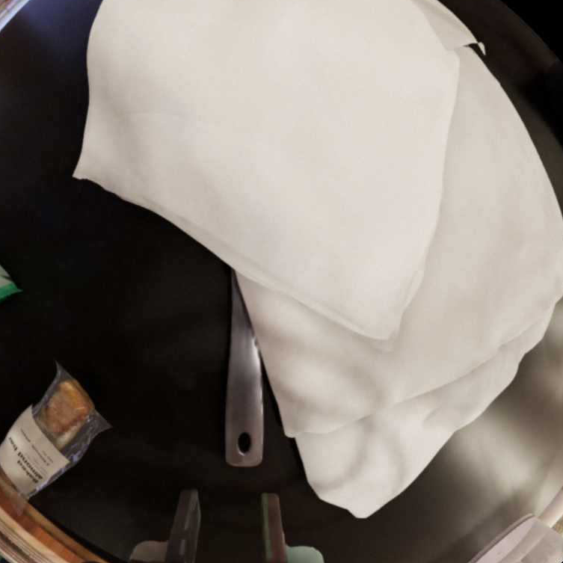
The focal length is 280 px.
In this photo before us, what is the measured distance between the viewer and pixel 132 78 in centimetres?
7.1

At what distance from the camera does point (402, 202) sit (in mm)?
88

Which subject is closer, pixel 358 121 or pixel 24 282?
pixel 358 121

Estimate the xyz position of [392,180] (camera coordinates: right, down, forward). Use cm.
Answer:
(3.8, -3.5, 8.6)

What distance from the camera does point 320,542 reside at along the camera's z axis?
0.451 feet

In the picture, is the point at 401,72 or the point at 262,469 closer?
the point at 401,72

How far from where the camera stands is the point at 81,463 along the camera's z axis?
11.3 cm

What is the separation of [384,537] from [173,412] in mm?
201

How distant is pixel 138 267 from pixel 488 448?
10.69 inches

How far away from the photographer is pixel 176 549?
2.09 inches

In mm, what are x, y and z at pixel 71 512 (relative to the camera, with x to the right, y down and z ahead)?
(-155, 174, 112)

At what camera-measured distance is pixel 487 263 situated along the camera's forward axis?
4.41 inches

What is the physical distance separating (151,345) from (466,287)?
0.149 metres

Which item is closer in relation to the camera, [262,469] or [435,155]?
[435,155]

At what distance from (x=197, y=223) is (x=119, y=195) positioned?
1.89 inches

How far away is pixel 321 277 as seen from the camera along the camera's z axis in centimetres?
9.1

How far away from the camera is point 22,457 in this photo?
8.3 centimetres
